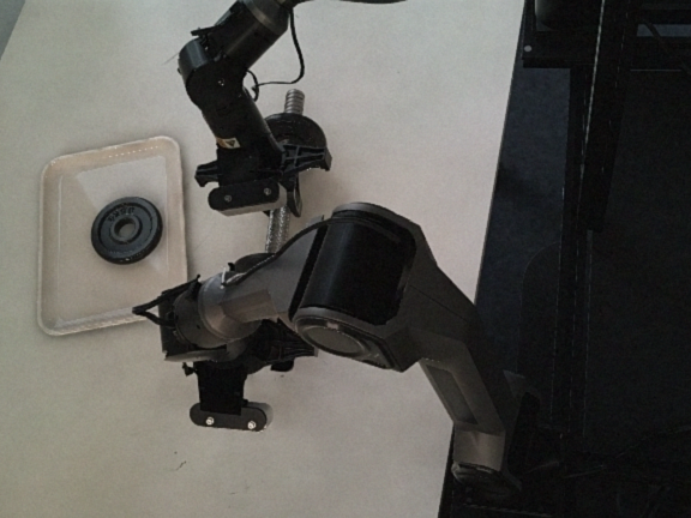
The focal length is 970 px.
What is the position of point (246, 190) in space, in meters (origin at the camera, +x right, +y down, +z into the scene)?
(-0.106, -0.074, 1.037)

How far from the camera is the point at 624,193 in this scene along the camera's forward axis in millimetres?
1172

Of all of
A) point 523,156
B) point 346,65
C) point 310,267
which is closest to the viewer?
point 310,267

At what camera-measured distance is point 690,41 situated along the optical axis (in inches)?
48.17

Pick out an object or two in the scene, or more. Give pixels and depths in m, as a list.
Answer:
- black plate (104, 240): 1.219 m

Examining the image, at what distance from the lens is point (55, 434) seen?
3.704 feet

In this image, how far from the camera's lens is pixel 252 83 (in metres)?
1.311

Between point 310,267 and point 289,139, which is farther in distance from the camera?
point 289,139

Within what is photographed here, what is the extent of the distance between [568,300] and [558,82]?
1.077 m

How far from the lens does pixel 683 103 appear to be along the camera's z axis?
121.4 centimetres

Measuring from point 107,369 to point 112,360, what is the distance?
13mm

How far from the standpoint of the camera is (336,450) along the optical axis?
1.070m

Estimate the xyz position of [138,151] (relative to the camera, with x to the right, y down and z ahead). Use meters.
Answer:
(-0.276, -0.143, 1.282)

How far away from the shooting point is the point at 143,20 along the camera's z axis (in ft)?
4.567

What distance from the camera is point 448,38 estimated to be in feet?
4.239

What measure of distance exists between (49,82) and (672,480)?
38.09 inches

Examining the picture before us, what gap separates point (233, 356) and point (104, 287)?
0.327 metres

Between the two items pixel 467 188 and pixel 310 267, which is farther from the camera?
pixel 467 188
